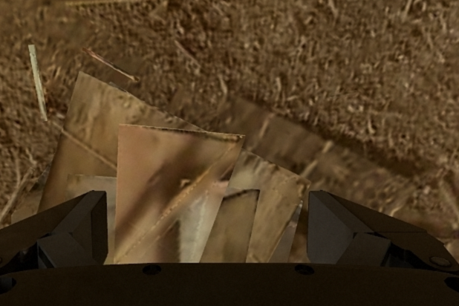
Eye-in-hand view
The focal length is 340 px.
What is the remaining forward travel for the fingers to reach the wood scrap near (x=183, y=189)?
0.041 m
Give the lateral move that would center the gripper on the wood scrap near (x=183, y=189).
left by 0.011 m
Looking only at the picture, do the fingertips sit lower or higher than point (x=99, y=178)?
lower
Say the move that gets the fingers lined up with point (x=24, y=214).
left by 0.102 m, down by 0.021 m
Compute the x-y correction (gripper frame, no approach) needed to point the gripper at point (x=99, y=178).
left by 0.057 m, up by 0.002 m
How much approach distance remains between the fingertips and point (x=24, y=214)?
0.048 m
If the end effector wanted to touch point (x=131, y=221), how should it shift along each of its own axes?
left by 0.040 m, down by 0.022 m, forward by 0.041 m
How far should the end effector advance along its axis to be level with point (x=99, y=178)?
0.042 m
